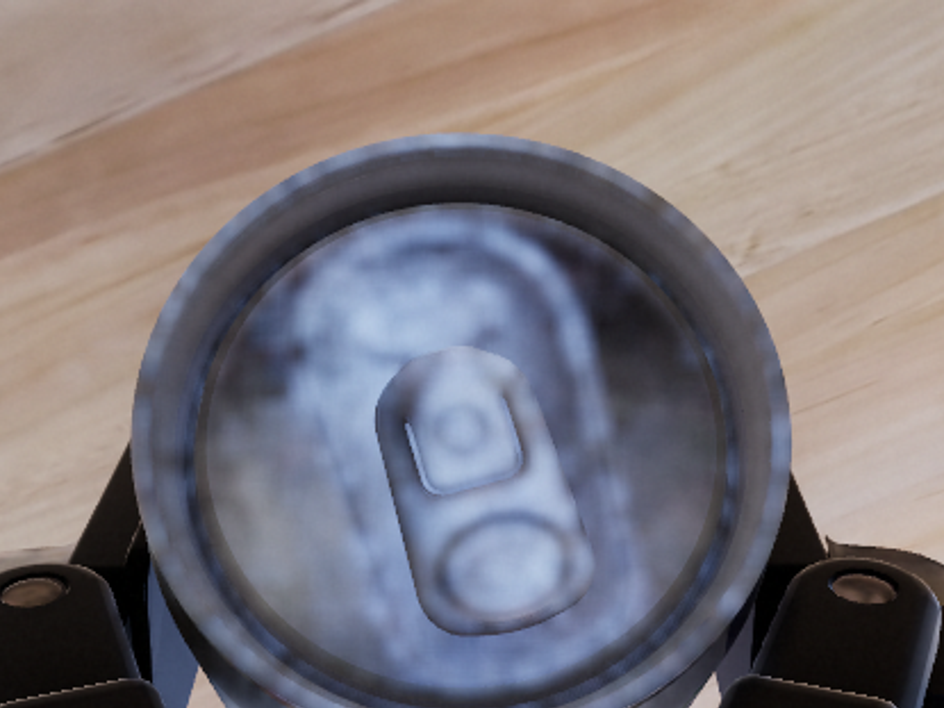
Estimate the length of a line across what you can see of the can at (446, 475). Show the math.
Actual size: about 5.0 cm
Edge pixels: (131, 475), (789, 475)
Apparent size = 789 - 131 = 658 px
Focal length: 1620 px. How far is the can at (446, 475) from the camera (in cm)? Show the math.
Depth = focal length * actual size / apparent size = 1620 * 5.0 / 658 = 12.3 cm
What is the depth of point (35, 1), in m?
0.279
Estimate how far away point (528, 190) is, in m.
0.137
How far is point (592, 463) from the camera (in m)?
0.127
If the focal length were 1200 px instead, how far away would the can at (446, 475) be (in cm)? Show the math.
Depth = focal length * actual size / apparent size = 1200 * 5.0 / 658 = 9.1 cm
